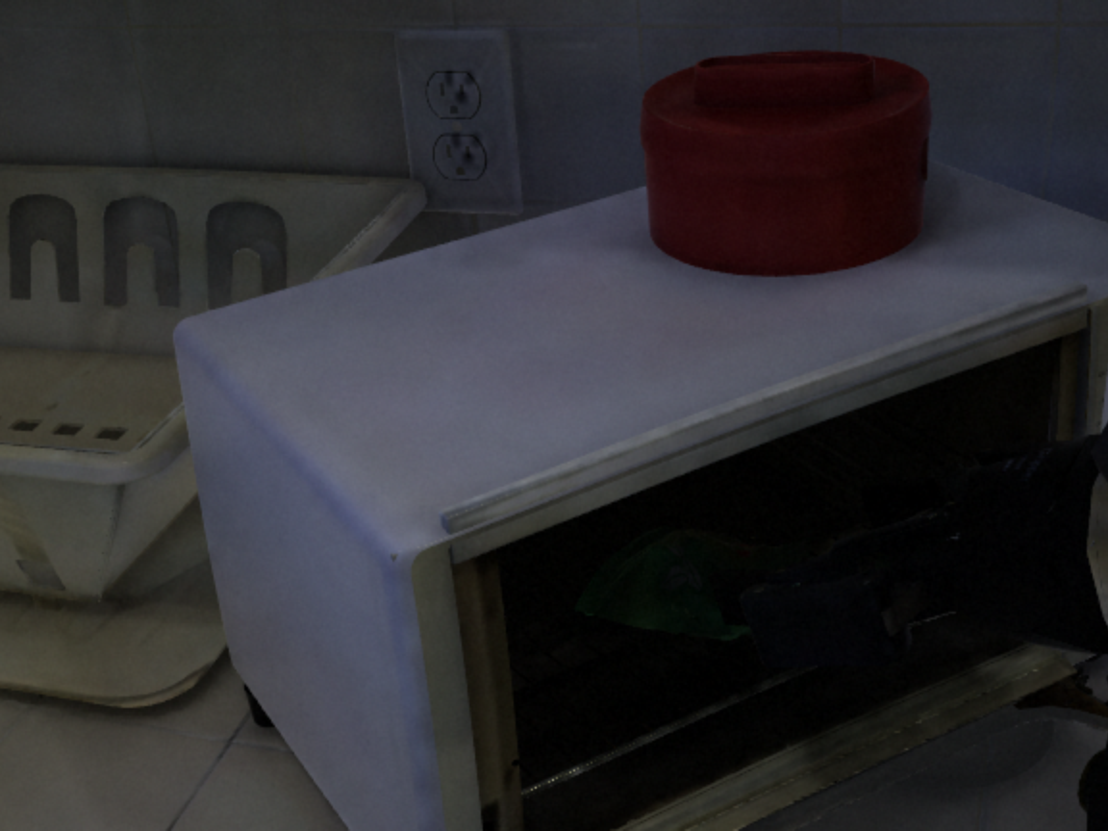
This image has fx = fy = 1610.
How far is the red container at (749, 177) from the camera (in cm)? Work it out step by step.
Actual span: about 11.5 cm
Edge pixels: (646, 173), (926, 153)
Span in pixels = sqrt((926 - 646)^2 + (173 - 153)^2) = 281 px
Distance = focal length * actual span / span in pixels = 1610 * 11.5 / 281 = 65.9 cm
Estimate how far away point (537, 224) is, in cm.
74.4
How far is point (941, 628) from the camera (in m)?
0.716
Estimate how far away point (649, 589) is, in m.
0.696
